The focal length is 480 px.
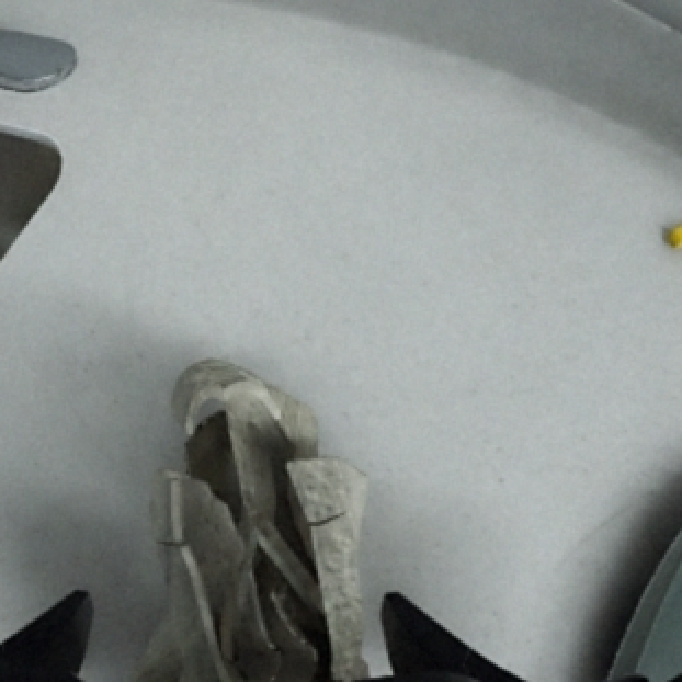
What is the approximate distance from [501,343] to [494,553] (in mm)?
101

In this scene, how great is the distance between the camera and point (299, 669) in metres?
0.102

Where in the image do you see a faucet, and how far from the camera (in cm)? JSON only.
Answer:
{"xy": [9, 51], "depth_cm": 25.3}

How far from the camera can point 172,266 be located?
0.222 meters

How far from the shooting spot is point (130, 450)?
0.604ft

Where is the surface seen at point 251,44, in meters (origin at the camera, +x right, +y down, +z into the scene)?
(-0.060, -0.221, 0.310)

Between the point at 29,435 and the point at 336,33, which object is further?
the point at 336,33

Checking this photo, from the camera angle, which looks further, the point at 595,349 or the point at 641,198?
the point at 641,198

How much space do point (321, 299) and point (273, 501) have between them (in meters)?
0.130

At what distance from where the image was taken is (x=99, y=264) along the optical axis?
0.706 ft

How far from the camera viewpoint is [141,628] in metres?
0.156

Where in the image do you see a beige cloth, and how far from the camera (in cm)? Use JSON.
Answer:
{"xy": [275, 492], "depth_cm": 11.3}

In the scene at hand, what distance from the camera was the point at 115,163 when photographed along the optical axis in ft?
0.796

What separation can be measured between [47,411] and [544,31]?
1.349 feet

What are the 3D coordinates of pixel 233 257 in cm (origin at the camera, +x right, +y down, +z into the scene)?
(-5.2, -4.1, 23.0)

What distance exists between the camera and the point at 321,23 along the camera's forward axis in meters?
0.337

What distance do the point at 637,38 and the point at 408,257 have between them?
10.66 inches

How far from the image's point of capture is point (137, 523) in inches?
6.81

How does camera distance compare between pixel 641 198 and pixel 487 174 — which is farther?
pixel 641 198
